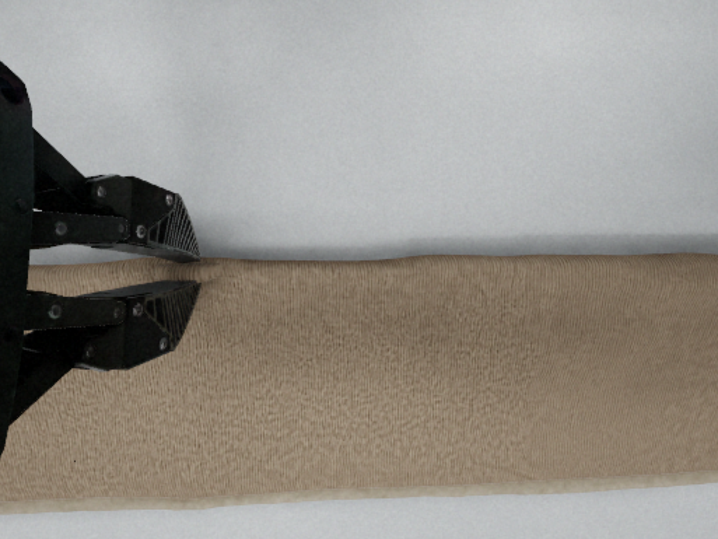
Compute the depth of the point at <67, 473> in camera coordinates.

204 millimetres or so.

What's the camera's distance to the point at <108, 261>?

Its depth is about 183 millimetres.

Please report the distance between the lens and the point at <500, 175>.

That's 218 millimetres.

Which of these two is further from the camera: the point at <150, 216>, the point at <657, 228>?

The point at <657, 228> is the more distant one.

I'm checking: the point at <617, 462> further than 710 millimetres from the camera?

No.

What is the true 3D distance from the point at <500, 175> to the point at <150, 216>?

Close to 192 millimetres.

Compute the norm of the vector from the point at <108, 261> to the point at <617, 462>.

They're about 359 millimetres apart.

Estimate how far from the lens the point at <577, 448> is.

Approximately 277 millimetres.

